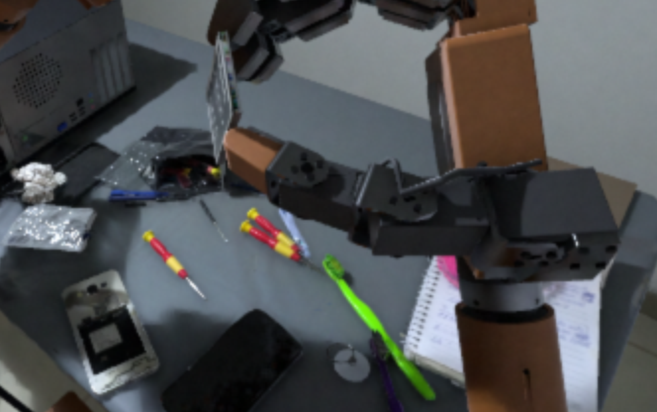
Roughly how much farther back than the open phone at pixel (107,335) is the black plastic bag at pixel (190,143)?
0.185 m
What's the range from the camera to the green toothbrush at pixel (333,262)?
0.653 m
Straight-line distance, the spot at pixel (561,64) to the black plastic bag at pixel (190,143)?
0.901 m
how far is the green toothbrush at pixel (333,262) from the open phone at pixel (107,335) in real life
0.270 m
